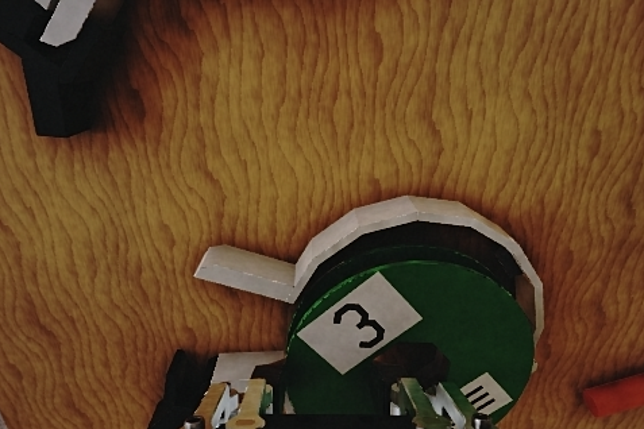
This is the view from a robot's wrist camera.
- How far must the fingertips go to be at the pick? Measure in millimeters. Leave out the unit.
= 191
